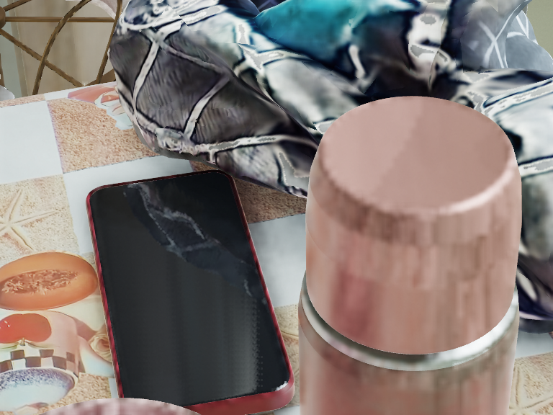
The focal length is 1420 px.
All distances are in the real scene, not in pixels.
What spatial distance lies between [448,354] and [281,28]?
0.321 meters

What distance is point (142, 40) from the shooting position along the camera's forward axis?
2.346ft

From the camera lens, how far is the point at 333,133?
387 mm

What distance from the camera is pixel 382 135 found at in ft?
1.265

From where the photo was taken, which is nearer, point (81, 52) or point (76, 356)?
point (76, 356)

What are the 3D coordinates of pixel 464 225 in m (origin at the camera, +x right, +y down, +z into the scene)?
(0.048, 0.005, 0.364)

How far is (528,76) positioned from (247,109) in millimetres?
139

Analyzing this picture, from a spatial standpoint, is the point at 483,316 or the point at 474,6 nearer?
the point at 483,316

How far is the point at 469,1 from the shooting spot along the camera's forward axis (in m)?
0.651

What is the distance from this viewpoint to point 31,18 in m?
1.056

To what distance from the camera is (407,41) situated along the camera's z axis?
0.655m

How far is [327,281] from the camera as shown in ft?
1.269

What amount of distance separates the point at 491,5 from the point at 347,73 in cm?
7.6

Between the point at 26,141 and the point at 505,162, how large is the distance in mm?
440

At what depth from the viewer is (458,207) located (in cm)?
36.2

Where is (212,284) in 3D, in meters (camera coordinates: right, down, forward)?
(-0.030, 0.036, 0.671)

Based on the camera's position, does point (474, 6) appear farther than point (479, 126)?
Yes
